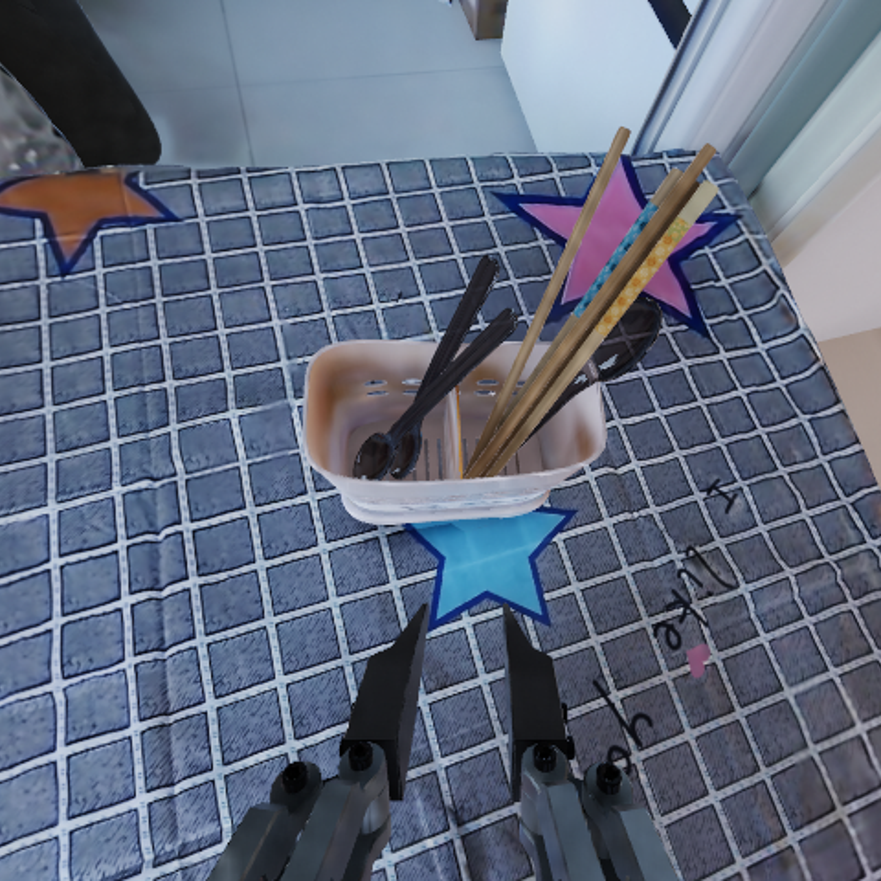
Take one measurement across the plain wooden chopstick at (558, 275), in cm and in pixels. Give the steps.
Actual size: about 21.0 cm
Opposite edges: (469, 471), (625, 128)
Apparent size = sqrt((625 - 469)^2 + (471 - 128)^2) = 377 px
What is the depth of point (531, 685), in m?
0.123
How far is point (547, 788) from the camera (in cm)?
8.9
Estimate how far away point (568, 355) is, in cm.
27.6
